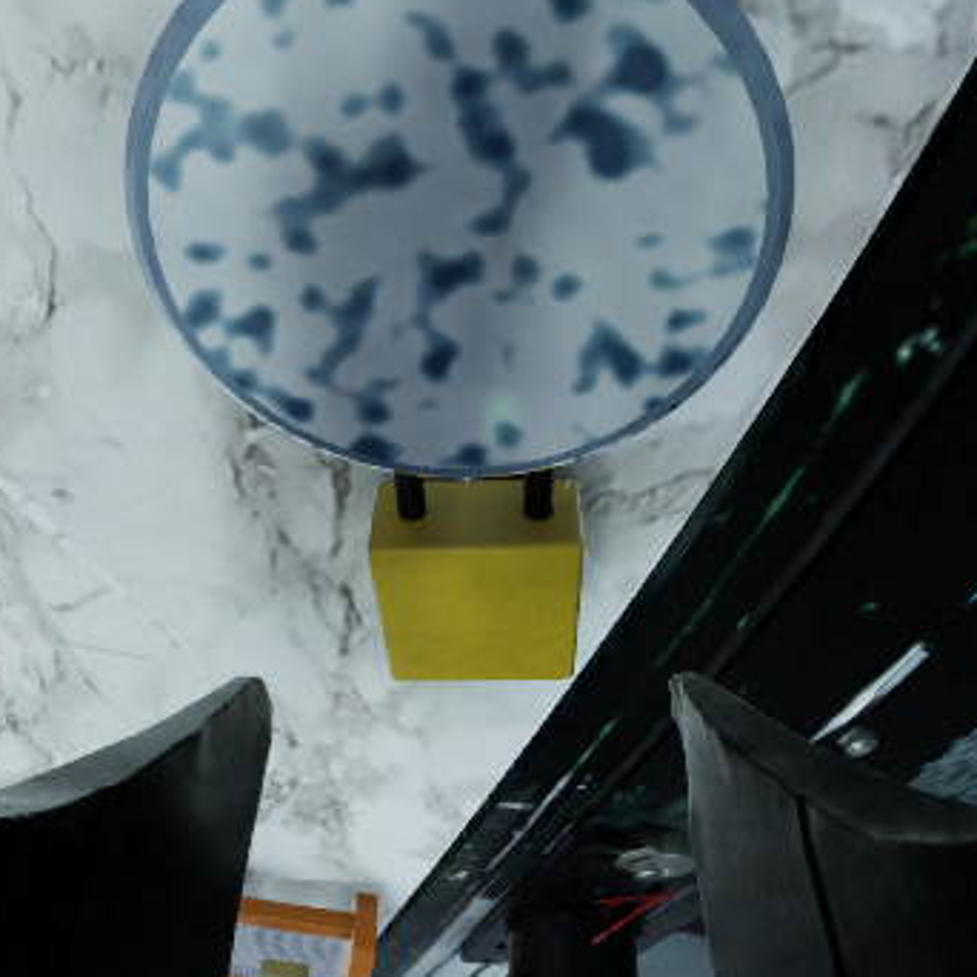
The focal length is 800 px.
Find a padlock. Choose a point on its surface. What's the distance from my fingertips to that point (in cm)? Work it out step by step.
Where the fingertips would meet: pixel (476, 669), depth ≈ 14.0 cm
Padlock: pixel (509, 587), depth ≈ 16.4 cm
Ahead = object depth − fingertip depth = 16.4 − 14.0 = 2.4 cm
Right of the fingertips ≈ 0.6 cm
Down from the fingertips ≈ -1.3 cm
Total distance = √(ahead² + right² + down²) = √(2.4² + 0.6² + (-1.3)²) = 2.8 cm
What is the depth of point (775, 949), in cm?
8.6
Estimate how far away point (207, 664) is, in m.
0.223
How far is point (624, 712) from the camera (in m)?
0.245
